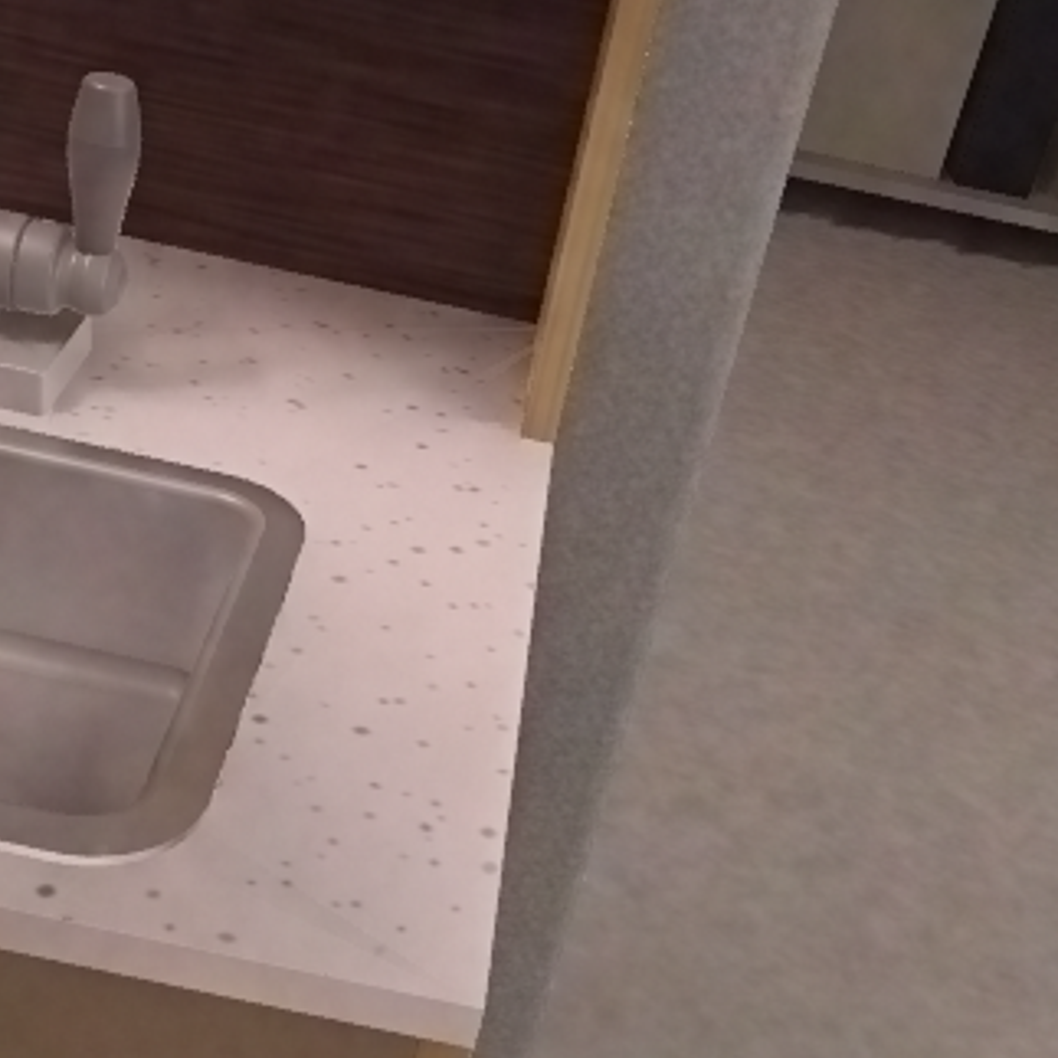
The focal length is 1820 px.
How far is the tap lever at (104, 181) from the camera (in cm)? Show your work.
Actual span ~ 5.6 cm
Edges: (104, 72), (104, 254)
Span in the image = 254 - 72 = 182 px
Distance = focal length * actual span / span in the image = 1820 * 5.6 / 182 = 56.0 cm
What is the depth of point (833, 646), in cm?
176.6
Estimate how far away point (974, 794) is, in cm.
159.3
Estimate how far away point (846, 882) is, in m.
1.45
